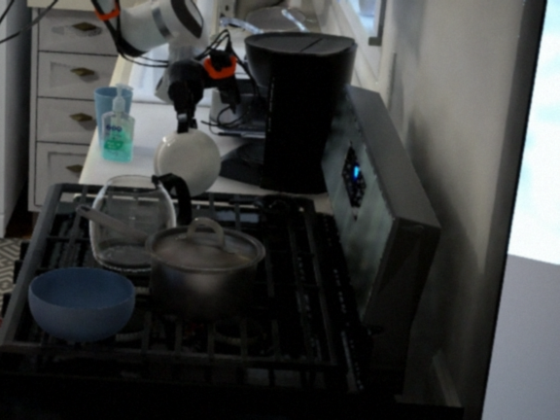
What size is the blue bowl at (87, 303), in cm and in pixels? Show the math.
Real size ~ 15.9 cm
Opposite edges: (29, 304), (133, 304)
Size in pixels = 133 - 29 = 104 px
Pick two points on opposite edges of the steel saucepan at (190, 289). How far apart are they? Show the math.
Real size ~ 16.4 cm
Opposite edges: (151, 286), (252, 294)
Size in pixels = sqrt((252 - 151)**2 + (294 - 286)**2) = 101 px
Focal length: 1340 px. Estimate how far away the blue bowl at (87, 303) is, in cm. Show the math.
Distance = focal length * real size / size in pixels = 1340 * 15.9 / 104 = 204.9 cm
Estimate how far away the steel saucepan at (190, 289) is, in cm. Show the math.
Distance = focal length * real size / size in pixels = 1340 * 16.4 / 101 = 217.6 cm
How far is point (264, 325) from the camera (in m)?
2.296
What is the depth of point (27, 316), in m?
2.211
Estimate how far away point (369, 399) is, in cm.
203.2
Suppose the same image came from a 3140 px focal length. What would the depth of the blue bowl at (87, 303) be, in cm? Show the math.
Distance = focal length * real size / size in pixels = 3140 * 15.9 / 104 = 480.1 cm
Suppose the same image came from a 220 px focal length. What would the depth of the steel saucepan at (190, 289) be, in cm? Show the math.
Distance = focal length * real size / size in pixels = 220 * 16.4 / 101 = 35.7 cm
